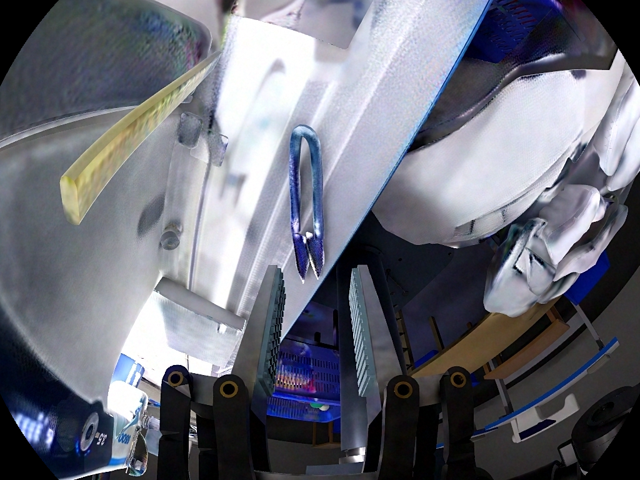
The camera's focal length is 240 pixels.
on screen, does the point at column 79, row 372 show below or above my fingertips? below
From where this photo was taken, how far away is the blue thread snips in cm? 16.2 centimetres
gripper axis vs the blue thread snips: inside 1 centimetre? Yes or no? no
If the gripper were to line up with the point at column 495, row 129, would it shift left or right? right
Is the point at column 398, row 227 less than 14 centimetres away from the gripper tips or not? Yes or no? no
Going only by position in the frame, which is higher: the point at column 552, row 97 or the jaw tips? the point at column 552, row 97
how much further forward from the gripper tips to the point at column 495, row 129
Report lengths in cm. 17.7 centimetres
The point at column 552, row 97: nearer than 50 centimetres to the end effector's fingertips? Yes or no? yes
